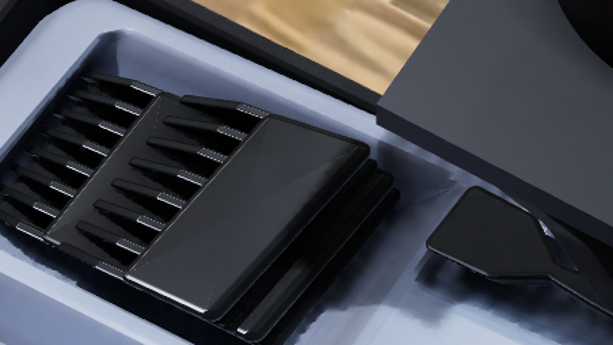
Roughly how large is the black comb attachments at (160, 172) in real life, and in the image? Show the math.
Physical size ≈ 7.5 cm
Endpoints: (59, 123), (349, 263)
Apparent size = sqrt((349 - 59)^2 + (263 - 123)^2) = 322 px
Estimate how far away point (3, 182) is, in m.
0.54
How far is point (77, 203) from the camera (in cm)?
51.5
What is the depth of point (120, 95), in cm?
54.2
